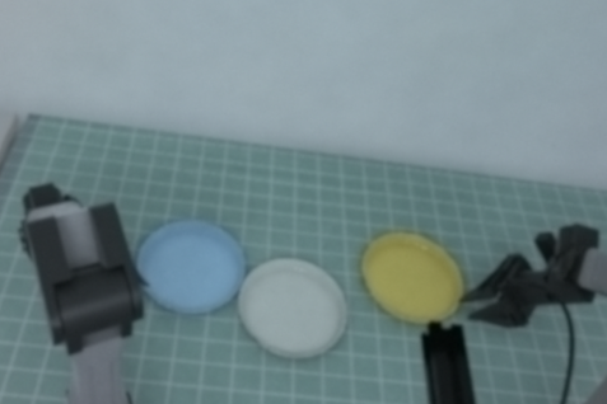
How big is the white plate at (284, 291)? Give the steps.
Real size ≈ 18.1 cm
Opposite edges: (239, 308), (345, 308)
Size in pixels = 345 − 239 = 106 px
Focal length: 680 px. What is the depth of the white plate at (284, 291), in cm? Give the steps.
Depth = focal length × real size / size in pixels = 680 × 18.1 / 106 = 116.1 cm
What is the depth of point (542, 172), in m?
1.428
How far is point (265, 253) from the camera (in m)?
1.215
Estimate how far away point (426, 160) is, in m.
1.418
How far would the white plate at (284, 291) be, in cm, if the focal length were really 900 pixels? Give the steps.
Depth = focal length × real size / size in pixels = 900 × 18.1 / 106 = 153.7 cm
